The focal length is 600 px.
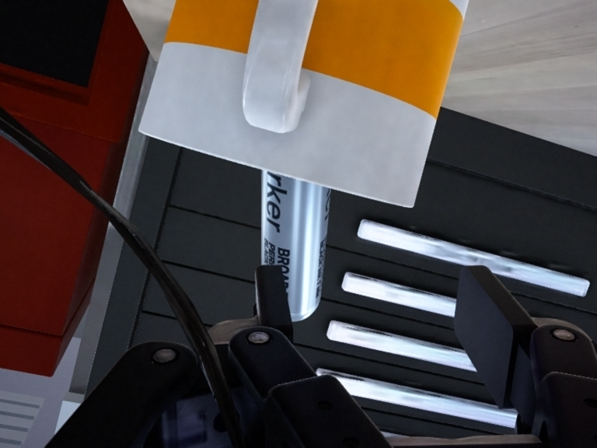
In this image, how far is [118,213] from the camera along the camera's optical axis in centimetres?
10.1

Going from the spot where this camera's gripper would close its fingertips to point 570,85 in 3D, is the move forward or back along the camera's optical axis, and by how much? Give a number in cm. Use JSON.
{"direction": "forward", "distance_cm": 17.1}

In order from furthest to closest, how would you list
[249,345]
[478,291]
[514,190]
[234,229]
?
[514,190] > [234,229] > [478,291] > [249,345]

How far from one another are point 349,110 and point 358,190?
0.055 feet

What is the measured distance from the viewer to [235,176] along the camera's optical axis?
1.837 feet

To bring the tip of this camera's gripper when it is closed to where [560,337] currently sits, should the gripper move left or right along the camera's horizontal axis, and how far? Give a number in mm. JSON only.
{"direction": "right", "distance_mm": 34}

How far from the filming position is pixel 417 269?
61.1cm

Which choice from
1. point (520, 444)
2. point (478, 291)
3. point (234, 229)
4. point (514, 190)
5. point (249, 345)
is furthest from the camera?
point (514, 190)

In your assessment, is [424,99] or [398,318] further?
[398,318]

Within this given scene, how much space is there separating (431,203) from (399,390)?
0.19 m

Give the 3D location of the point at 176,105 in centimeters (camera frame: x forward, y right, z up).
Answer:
(12.8, -2.6, 2.5)

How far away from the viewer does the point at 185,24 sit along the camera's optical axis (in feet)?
0.43

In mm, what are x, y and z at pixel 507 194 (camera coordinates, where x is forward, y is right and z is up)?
(613, 213, 30)

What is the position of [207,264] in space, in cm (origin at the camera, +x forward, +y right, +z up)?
(57.0, -8.5, -3.8)

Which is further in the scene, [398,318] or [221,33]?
[398,318]

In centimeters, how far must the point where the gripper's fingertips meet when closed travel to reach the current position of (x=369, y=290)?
42.6

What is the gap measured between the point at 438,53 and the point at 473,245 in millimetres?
510

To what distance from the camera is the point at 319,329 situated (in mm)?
602

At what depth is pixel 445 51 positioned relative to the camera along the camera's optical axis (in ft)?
0.44

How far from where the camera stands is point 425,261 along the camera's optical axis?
61.0 cm

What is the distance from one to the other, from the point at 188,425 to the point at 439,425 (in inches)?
23.10

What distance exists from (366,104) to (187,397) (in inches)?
2.64

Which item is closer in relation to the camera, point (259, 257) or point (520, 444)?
point (520, 444)

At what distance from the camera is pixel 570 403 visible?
0.10m

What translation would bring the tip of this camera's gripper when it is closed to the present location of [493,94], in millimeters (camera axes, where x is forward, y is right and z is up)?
(269, 122, 114)

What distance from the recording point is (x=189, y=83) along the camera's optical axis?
0.13 m

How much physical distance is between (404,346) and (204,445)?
1.690 feet
